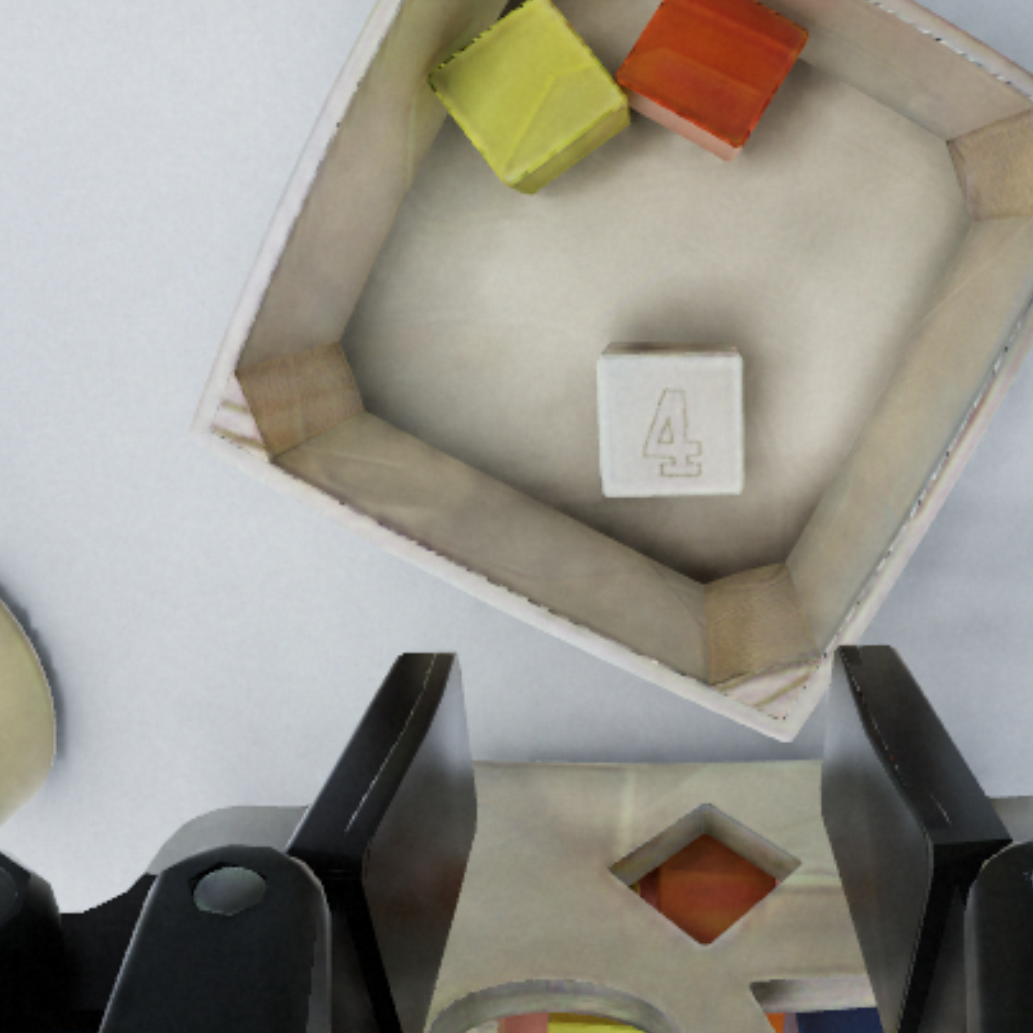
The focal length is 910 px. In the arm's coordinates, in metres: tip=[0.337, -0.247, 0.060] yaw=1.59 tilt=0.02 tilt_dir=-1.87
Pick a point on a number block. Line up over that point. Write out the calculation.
Number block: at (651, 404)
Spot straight below the gripper: (660, 467)
Error right in the image ≈ -0.002 m
Error up in the image ≈ 0.020 m
Image right, in the arm's axes = (cos(yaw), sin(yaw)) = (cos(1.59), sin(1.59)) = (-0.019, 1.000)
Image up, in the arm's axes = (-sin(yaw), cos(yaw)) = (-1.000, -0.019)
Move = error right × image right + error up × image up = -0.002 × (-0.019, 1.000) + 0.020 × (-1.000, -0.019) = (-0.020, -0.002) m
New position = tip + move = (0.337, -0.247) + (-0.020, -0.002) = (0.317, -0.249) m
Distance to move = √((-0.020)² + (-0.002)²) = 0.02010 m
Already lined up (within 0.02 m)? 0.02010 ≥ 0.02, so no
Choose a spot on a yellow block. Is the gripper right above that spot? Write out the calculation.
Yellow block: at (519, 116)
Spot straight below the gripper: (660, 467)
Error right in the image ≈ -0.028 m
Error up in the image ≈ 0.079 m
Image right, in the arm's axes = (cos(yaw), sin(yaw)) = (cos(1.59), sin(1.59)) = (-0.019, 1.000)
Image up, in the arm's axes = (-sin(yaw), cos(yaw)) = (-1.000, -0.019)
Move = error right × image right + error up × image up = -0.028 × (-0.019, 1.000) + 0.079 × (-1.000, -0.019) = (-0.078, -0.030) m
New position = tip + move = (0.337, -0.247) + (-0.078, -0.030) = (0.259, -0.277) m
Distance to move = √((-0.078)² + (-0.030)²) = 0.084 m
Lined up (within 0.02 m)? 0.084 ≥ 0.02, so no
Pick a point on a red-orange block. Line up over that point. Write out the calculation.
Red-orange block: at (720, 87)
Spot straight below the gripper: (660, 467)
Error right in the image ≈ 0.012 m
Error up in the image ≈ 0.084 m
Image right, in the arm's axes = (cos(yaw), sin(yaw)) = (cos(1.59), sin(1.59)) = (-0.019, 1.000)
Image up, in the arm's axes = (-sin(yaw), cos(yaw)) = (-1.000, -0.019)
Move = error right × image right + error up × image up = 0.012 × (-0.019, 1.000) + 0.084 × (-1.000, -0.019) = (-0.084, 0.010) m
New position = tip + move = (0.337, -0.247) + (-0.084, 0.010) = (0.253, -0.237) m
Distance to move = √((-0.084)² + 0.010²) = 0.085 m
Already lined up (within 0.02 m)? 0.085 ≥ 0.02, so no
